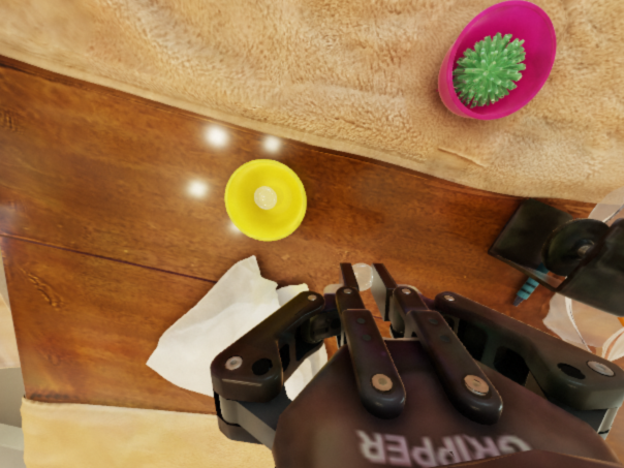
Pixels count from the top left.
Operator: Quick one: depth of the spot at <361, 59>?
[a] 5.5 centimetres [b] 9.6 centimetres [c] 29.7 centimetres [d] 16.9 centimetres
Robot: d
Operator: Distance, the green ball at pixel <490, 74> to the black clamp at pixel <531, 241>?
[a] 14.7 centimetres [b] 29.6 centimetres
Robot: a
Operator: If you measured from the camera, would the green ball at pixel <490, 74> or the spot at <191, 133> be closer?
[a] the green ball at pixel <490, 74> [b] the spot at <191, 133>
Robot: a
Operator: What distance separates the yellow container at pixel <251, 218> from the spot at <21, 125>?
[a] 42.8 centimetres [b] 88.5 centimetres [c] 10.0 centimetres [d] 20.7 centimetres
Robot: d
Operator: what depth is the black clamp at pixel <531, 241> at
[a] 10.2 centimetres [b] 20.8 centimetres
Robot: b
